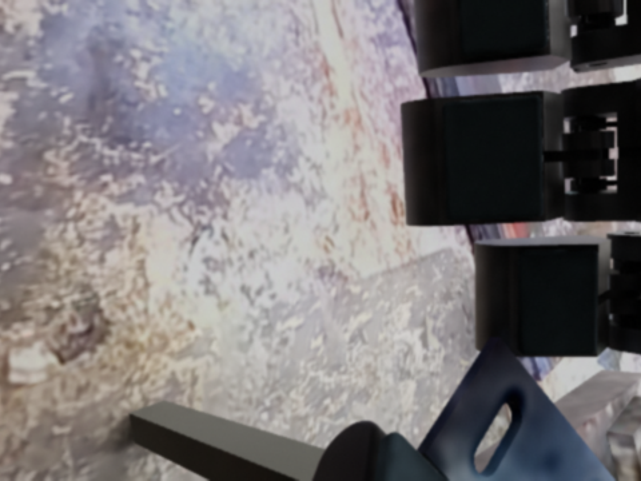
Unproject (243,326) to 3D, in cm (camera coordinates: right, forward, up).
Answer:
(-14.2, 108.2, -16.1)

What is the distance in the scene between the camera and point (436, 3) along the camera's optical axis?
104mm

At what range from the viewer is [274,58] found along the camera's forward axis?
1.180 m

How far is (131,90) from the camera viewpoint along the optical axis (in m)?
0.997

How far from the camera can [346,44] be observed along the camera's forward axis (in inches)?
51.30

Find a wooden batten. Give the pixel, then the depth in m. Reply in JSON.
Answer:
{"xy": [640, 422], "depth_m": 0.415}

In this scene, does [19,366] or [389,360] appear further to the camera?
[389,360]

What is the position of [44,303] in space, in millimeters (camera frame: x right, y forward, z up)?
(-412, 888, -95)

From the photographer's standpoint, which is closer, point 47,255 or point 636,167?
point 636,167

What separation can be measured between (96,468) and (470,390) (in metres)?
0.938

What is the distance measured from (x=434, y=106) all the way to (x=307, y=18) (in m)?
1.224

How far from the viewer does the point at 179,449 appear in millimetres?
795

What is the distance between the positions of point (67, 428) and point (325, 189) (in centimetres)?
64.9

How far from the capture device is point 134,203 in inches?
38.66

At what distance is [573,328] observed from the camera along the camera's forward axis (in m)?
0.117

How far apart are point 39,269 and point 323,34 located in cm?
75.7

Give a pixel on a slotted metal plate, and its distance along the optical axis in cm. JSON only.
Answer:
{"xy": [536, 454], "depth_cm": 11.6}

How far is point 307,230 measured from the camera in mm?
1190
